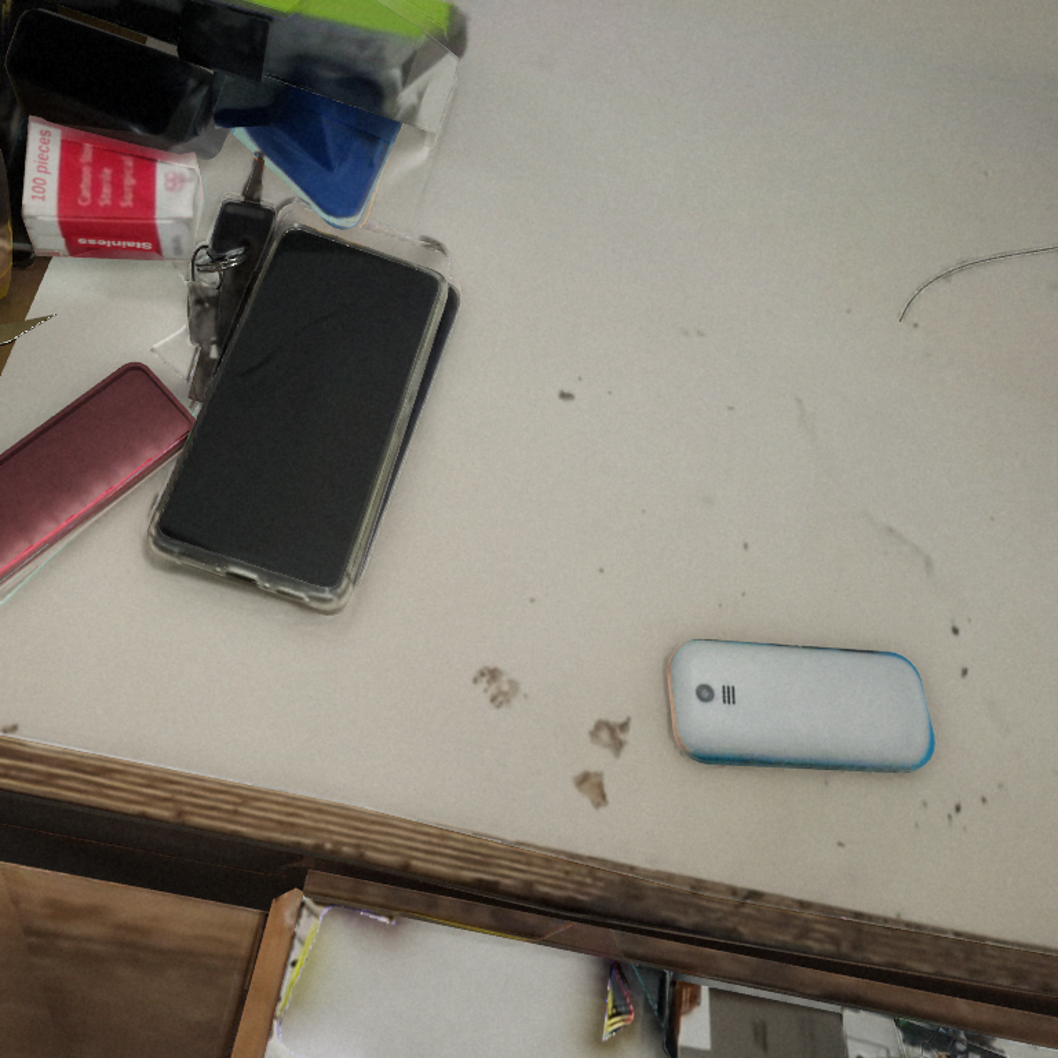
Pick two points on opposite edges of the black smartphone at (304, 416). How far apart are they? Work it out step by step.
Actual size ≈ 9.1 cm
Edge pixels: (211, 384), (399, 449)
Size in pixels = √((399 - 211)² + (449 - 384)²) = 199 px
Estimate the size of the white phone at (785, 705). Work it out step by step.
Actual size ≈ 11.9 cm
Edge pixels: (669, 700), (928, 712)
Size in pixels = √((928 - 669)² + (712 - 700)²) = 259 px
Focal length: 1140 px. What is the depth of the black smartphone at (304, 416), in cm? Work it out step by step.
Distance from the camera = focal length × actual size / size in pixels = 1140 × 9.1 / 199 = 52.1 cm
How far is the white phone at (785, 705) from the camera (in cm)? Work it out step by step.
Distance from the camera = focal length × actual size / size in pixels = 1140 × 11.9 / 259 = 52.4 cm
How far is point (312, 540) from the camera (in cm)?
49.3
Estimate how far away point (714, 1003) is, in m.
0.447
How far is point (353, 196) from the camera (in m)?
0.588
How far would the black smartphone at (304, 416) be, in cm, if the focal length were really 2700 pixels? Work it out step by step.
Distance from the camera = focal length × actual size / size in pixels = 2700 × 9.1 / 199 = 123.5 cm
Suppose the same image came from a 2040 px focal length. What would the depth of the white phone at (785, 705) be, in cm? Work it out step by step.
Distance from the camera = focal length × actual size / size in pixels = 2040 × 11.9 / 259 = 93.7 cm
